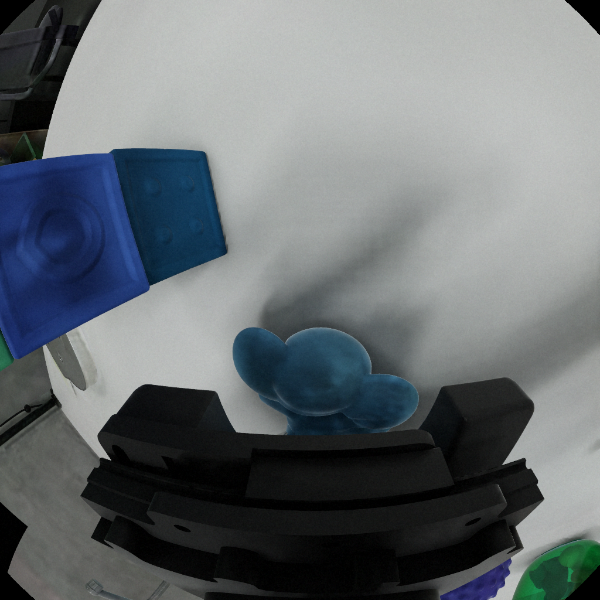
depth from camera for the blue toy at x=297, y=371 3.7 inches
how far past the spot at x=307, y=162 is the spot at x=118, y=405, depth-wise 7.2 inches
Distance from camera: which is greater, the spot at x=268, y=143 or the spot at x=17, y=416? The spot at x=17, y=416
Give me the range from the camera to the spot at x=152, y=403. 1.8 inches
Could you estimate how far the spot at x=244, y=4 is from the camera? 3.1 inches
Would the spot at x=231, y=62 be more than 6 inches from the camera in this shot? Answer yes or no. No
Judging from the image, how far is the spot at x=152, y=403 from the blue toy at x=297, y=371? 2.2 inches
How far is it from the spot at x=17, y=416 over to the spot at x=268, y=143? 40.3 inches
